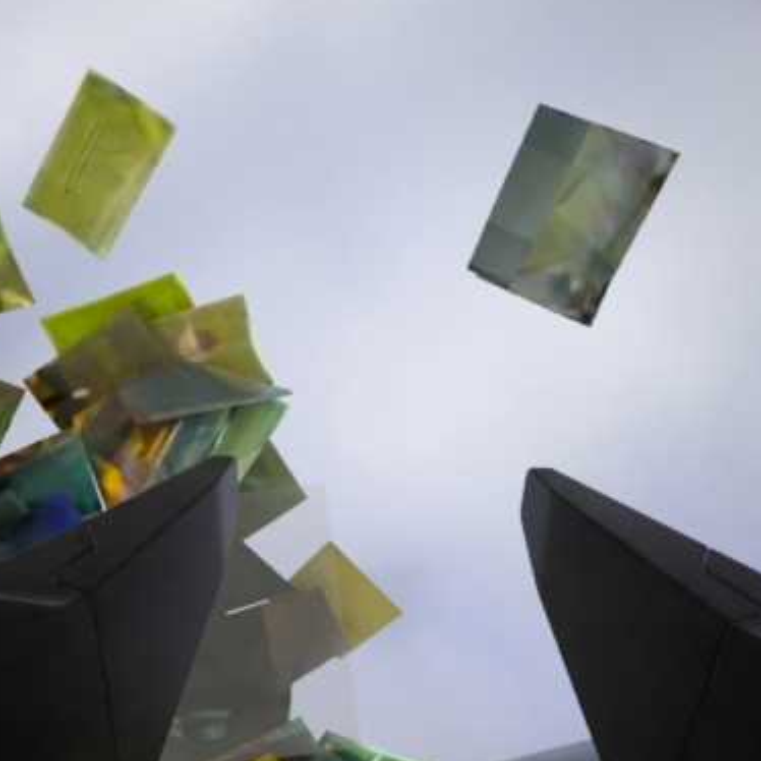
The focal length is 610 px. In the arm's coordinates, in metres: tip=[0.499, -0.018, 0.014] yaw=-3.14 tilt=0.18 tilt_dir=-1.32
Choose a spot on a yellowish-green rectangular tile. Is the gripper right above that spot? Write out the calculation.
Yellowish-green rectangular tile: pixel (123, 139)
Spot straight below the gripper: (380, 413)
Gap right in the picture ≈ -0.072 m
Gap up in the picture ≈ 0.072 m
Picture right, in the arm's axes = (cos(yaw), sin(yaw)) = (cos(-3.14), sin(-3.14)) = (-1.000, -0.002)
Picture up, in the arm's axes = (-sin(yaw), cos(yaw)) = (0.002, -1.000)
Move = gap right × picture right + gap up × picture up = -0.072 × (-1.000, -0.002) + 0.072 × (0.002, -1.000) = (0.072, -0.072) m
New position = tip + move = (0.499, -0.018) + (0.072, -0.072) = (0.571, -0.090) m
Length of the move = √(0.072² + (-0.072)²) = 0.102 m
Lined up (within 0.02 m)? 0.102 ≥ 0.02, so no
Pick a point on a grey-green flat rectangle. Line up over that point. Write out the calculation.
Grey-green flat rectangle: pixel (572, 173)
Spot straight below the gripper: (380, 413)
Gap right in the picture ≈ 0.045 m
Gap up in the picture ≈ 0.065 m
Picture right, in the arm's axes = (cos(yaw), sin(yaw)) = (cos(-3.14), sin(-3.14)) = (-1.000, -0.002)
Picture up, in the arm's axes = (-sin(yaw), cos(yaw)) = (0.002, -1.000)
Move = gap right × picture right + gap up × picture up = 0.045 × (-1.000, -0.002) + 0.065 × (0.002, -1.000) = (-0.045, -0.065) m
New position = tip + move = (0.499, -0.018) + (-0.045, -0.065) = (0.454, -0.083) m
Length of the move = √((-0.045)² + (-0.065)²) = 0.079 m
Already lined up (within 0.02 m)? 0.079 ≥ 0.02, so no
